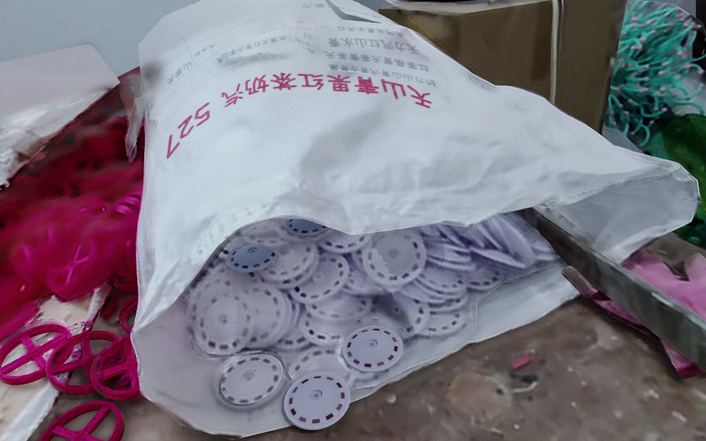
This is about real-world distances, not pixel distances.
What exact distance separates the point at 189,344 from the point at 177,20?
0.716 metres

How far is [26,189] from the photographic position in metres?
0.624

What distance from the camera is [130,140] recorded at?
27.80 inches

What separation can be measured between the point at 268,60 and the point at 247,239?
26.3 centimetres

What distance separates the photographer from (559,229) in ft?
1.598

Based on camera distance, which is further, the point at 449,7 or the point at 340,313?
the point at 449,7

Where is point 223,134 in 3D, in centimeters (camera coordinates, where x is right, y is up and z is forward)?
(-12.5, 8.3, 46.2)

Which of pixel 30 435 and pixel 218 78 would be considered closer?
pixel 30 435

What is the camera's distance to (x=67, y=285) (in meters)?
0.496

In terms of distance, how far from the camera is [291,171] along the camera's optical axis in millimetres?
360

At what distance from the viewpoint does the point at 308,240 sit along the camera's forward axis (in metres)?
0.465

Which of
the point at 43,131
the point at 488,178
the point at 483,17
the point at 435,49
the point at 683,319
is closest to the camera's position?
the point at 683,319

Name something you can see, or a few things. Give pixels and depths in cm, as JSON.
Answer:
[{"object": "white disc", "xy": [321, 400], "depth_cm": 36.9}, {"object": "magenta wheel", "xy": [118, 395], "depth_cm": 39.5}]

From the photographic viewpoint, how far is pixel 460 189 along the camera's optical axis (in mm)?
441

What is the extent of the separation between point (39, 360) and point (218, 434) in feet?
0.681

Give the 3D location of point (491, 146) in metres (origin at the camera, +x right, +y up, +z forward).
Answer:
(0.138, 0.074, 0.481)

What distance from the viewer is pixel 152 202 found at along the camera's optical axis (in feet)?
1.666

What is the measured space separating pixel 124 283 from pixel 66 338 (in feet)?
0.319
